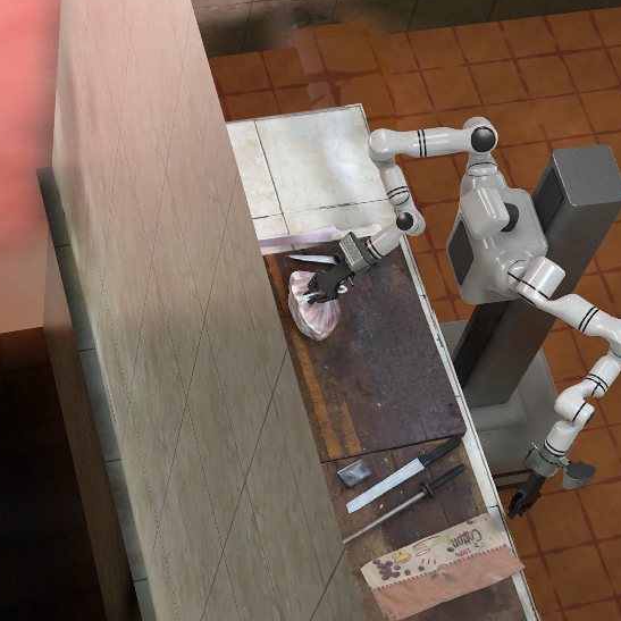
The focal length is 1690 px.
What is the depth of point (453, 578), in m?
4.166
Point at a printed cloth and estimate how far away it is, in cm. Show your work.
Position in the image: (459, 546)
Edge pixels: (429, 536), (455, 598)
Apparent size = sqrt((455 - 429)^2 + (598 - 536)^2) = 67 px
Real size ≈ 16.8 cm
Distance from the camera = focal length * real size / apparent size = 1690 * 16.8 / 67 = 423.8 cm
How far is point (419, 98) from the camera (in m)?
6.099
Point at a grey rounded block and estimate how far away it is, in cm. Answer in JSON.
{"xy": [347, 476], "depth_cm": 423.4}
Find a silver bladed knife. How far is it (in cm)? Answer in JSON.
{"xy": [419, 460], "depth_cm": 430.3}
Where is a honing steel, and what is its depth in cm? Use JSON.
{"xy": [442, 480], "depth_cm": 425.6}
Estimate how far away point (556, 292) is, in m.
4.520
